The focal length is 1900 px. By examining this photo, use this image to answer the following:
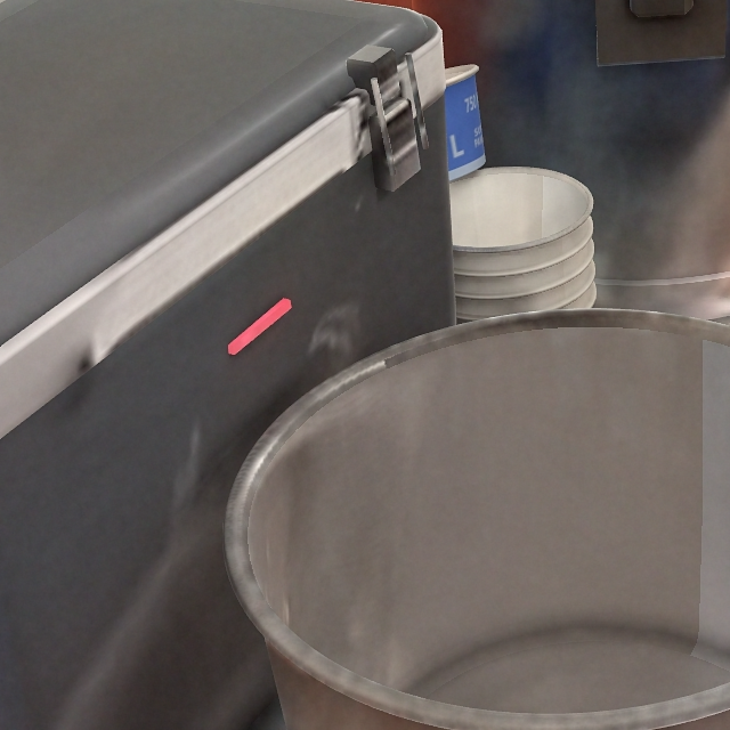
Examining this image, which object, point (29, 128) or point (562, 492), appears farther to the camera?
point (562, 492)

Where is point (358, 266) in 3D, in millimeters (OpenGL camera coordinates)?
(-4, 59, -1142)

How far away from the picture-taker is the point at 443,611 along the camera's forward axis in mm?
1178

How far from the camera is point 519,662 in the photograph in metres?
1.186

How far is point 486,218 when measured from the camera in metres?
1.386

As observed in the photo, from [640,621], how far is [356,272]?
0.285 meters

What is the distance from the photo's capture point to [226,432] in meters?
1.064

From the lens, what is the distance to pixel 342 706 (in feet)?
2.932

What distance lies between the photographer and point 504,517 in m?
1.169

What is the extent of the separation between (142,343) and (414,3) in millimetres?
624

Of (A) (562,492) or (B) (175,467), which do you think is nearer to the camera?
(B) (175,467)

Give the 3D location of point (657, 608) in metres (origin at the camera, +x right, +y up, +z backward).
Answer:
(0.183, -0.152, -1.184)

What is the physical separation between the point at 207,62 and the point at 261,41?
0.130ft

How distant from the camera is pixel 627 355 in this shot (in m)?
1.111

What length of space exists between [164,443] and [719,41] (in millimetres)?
539

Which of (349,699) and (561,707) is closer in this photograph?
(349,699)

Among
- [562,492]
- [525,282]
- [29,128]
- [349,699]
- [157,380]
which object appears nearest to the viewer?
[349,699]

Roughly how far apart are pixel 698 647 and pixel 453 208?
379 mm

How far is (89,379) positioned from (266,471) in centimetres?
12.7

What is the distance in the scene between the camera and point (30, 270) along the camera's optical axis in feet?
3.069

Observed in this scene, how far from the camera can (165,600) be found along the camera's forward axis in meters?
1.053

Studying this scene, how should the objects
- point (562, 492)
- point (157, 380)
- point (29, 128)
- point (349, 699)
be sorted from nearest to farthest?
1. point (349, 699)
2. point (157, 380)
3. point (29, 128)
4. point (562, 492)

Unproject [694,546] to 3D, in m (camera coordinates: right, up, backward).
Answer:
(0.200, -0.110, -1.151)
